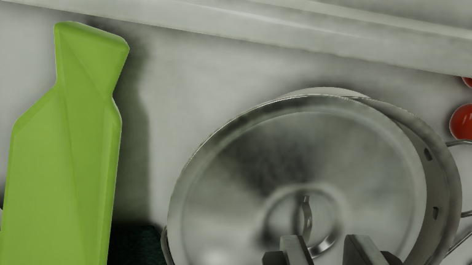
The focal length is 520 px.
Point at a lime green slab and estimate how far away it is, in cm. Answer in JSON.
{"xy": [48, 188], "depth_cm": 19.6}
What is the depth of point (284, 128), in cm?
18.0
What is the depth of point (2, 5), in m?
0.201
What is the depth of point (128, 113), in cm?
22.0
